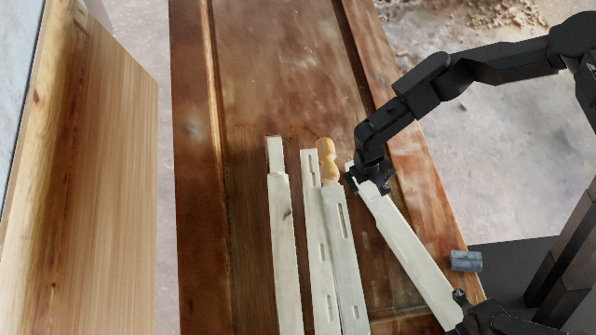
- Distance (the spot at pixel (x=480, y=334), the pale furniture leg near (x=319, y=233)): 0.54 metres
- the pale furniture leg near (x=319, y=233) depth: 1.66 metres
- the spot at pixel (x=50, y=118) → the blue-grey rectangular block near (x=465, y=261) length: 1.64 metres
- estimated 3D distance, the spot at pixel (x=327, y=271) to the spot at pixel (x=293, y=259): 0.10 metres
